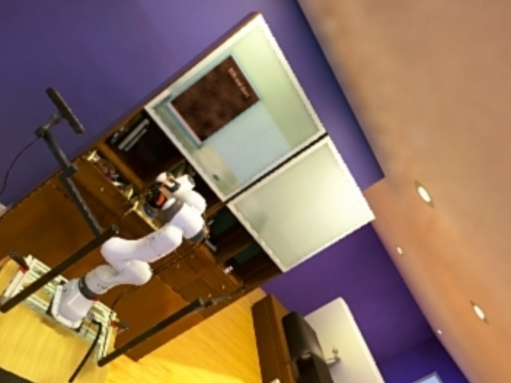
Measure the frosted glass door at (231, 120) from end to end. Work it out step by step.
Real size ≈ 73.9 cm
Endpoints: (186, 157), (293, 72)
Size in the image = √((293 − 186)² + (157 − 72)²) = 137 px
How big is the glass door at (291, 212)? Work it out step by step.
Real size ≈ 74.0 cm
Endpoints: (253, 236), (351, 176)
Size in the image = √((351 − 253)² + (236 − 176)²) = 115 px
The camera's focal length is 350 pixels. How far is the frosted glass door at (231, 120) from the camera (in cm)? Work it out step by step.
Distance from the camera = focal length × real size ÷ size in the image = 350 × 73.9 ÷ 137 = 188.8 cm
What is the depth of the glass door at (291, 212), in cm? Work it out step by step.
Distance from the camera = focal length × real size ÷ size in the image = 350 × 74.0 ÷ 115 = 225.2 cm
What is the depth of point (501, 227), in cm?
129.1
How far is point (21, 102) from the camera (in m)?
2.10
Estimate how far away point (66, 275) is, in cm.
229.5
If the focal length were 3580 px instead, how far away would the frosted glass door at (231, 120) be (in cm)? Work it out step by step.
Distance from the camera = focal length × real size ÷ size in the image = 3580 × 73.9 ÷ 137 = 1931.1 cm
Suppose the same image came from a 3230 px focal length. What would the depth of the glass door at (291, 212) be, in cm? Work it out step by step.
Distance from the camera = focal length × real size ÷ size in the image = 3230 × 74.0 ÷ 115 = 2078.4 cm
